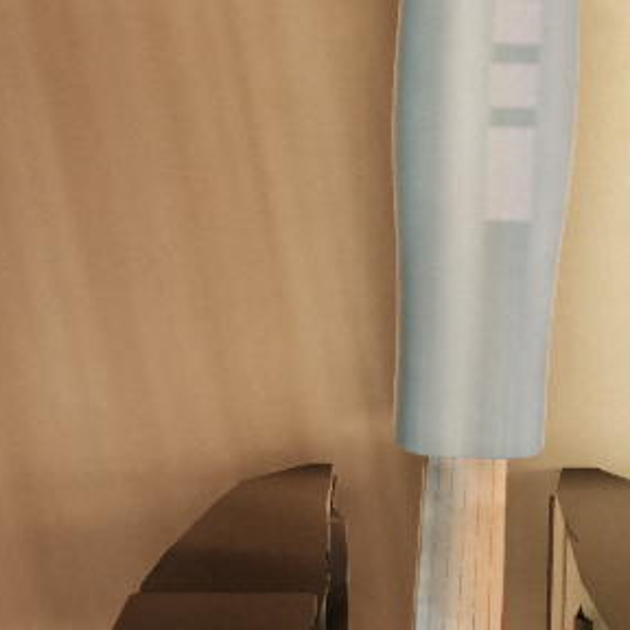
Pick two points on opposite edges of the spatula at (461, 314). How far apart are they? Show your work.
Real size ≈ 1.4 cm
Edge pixels: (396, 314), (553, 314)
Size in the image = 553 - 396 = 157 px
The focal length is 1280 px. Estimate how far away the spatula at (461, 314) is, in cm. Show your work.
Depth = focal length × real size / size in the image = 1280 × 1.4 / 157 = 11.4 cm
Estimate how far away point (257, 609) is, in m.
0.10
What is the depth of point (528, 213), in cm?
11.1
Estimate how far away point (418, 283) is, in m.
0.11
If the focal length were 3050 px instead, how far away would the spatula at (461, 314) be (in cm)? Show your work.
Depth = focal length × real size / size in the image = 3050 × 1.4 / 157 = 27.2 cm
